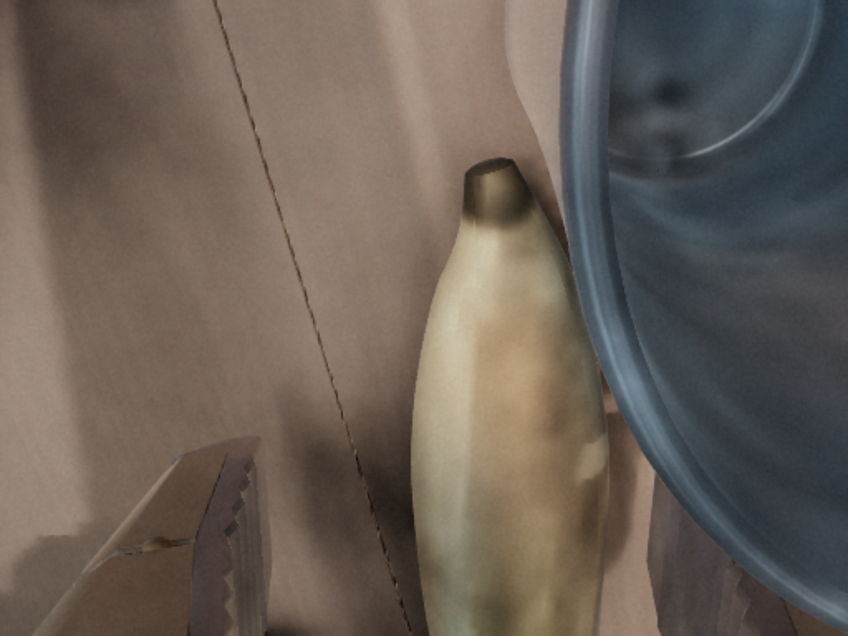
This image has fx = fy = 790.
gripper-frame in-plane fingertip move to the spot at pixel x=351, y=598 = Left: 2.2cm, down: 3.8cm
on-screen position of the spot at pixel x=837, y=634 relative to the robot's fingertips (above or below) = Below
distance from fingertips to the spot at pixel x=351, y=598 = 4.8cm
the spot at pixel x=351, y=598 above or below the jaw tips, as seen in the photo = Below
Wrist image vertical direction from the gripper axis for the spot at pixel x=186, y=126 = Up
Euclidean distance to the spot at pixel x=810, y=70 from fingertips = 9.1cm
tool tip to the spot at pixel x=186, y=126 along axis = 1.3cm
